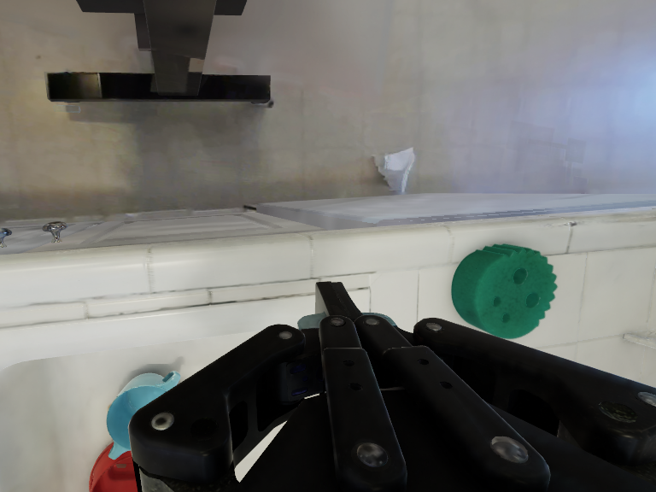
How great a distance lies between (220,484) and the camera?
0.073m

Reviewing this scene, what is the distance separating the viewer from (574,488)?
0.076m

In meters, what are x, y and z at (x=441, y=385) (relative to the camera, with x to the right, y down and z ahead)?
(0.023, 0.032, 0.091)

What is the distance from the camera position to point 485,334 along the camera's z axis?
0.404 ft

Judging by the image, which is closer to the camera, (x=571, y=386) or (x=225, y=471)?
(x=225, y=471)

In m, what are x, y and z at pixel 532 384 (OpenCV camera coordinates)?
(0.050, 0.036, 0.109)

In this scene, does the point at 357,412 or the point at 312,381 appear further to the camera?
the point at 312,381

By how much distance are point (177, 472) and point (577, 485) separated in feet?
0.247

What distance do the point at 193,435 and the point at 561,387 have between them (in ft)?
0.289

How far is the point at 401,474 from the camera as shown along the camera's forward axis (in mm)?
67

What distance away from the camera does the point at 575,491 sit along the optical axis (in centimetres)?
7.6

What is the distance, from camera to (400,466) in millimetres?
68

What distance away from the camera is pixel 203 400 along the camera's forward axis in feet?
0.274

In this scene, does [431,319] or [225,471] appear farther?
[431,319]

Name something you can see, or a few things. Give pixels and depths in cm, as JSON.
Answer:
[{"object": "green sponge", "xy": [500, 288], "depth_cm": 41.4}]

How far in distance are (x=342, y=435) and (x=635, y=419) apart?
64 millimetres

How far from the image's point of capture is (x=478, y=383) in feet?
0.415
